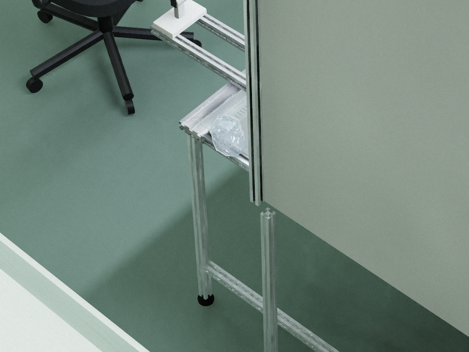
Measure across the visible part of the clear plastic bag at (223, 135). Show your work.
True size ≈ 8.5 cm
Opposite edges: (212, 139), (242, 130)
Apparent size = √((242 − 212)² + (139 − 130)²) = 31 px
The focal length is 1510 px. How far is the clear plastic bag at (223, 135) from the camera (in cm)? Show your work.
Distance = focal length × true size / apparent size = 1510 × 8.5 / 31 = 414.0 cm
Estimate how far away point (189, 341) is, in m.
4.59
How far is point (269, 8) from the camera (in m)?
3.52
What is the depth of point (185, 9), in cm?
438.7
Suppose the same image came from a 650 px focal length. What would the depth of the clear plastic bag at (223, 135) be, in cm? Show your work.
Distance = focal length × true size / apparent size = 650 × 8.5 / 31 = 178.2 cm
